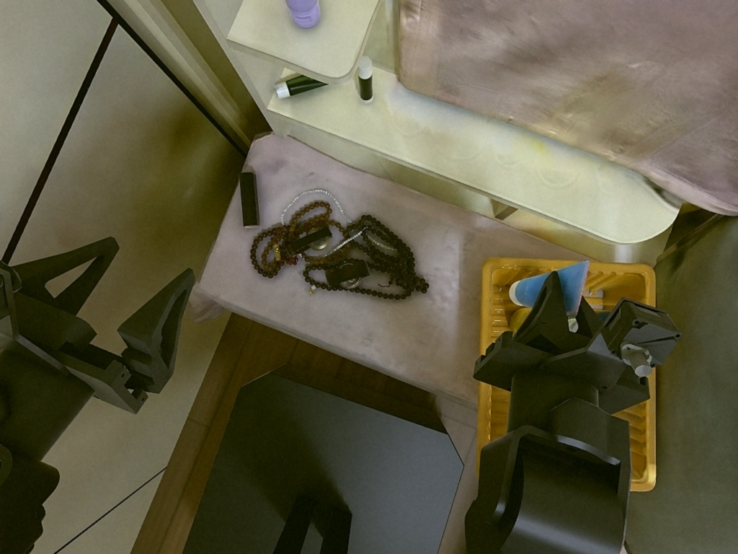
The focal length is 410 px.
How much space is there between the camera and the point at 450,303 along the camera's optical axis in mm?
562

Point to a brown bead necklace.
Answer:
(307, 226)

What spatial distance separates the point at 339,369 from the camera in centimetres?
128.8

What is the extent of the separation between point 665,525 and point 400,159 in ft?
1.826

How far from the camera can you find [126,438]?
0.948 metres

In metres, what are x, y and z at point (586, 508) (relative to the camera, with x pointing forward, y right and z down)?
(0.225, 0.121, 0.129)

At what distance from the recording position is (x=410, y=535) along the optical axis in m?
1.007

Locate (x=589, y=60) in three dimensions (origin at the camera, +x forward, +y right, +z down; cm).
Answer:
(33.2, 18.1, -17.7)

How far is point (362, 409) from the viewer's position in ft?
3.395

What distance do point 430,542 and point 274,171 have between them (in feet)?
3.147

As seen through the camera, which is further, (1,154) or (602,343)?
(1,154)

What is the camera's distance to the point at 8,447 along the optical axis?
216 millimetres

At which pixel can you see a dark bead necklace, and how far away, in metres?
(409, 281), 0.549 metres

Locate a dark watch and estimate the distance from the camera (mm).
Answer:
(354, 275), 521 mm

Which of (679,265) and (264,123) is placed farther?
(264,123)

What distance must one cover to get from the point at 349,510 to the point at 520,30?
1057 millimetres

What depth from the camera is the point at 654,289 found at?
494 millimetres

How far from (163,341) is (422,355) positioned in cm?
35.0

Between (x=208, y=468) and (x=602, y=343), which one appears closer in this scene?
(x=602, y=343)

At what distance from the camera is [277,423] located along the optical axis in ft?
3.401
